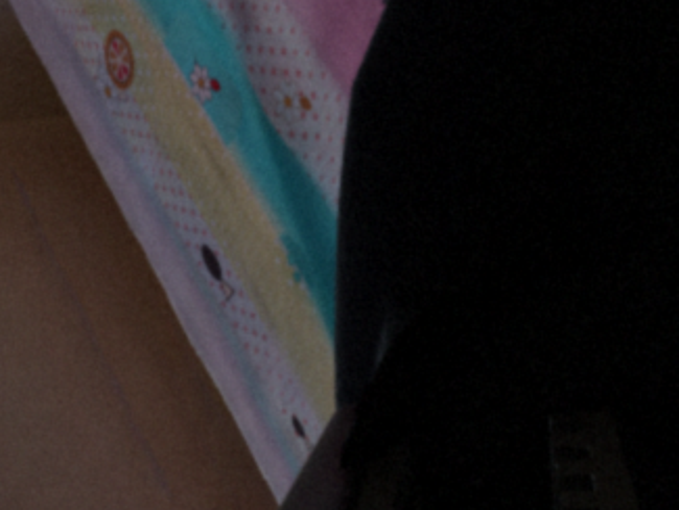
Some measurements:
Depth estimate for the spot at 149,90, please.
113.9 cm

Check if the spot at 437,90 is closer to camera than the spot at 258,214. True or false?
true

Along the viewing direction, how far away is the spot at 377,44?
7.3 cm

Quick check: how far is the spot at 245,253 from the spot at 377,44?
97.6 cm

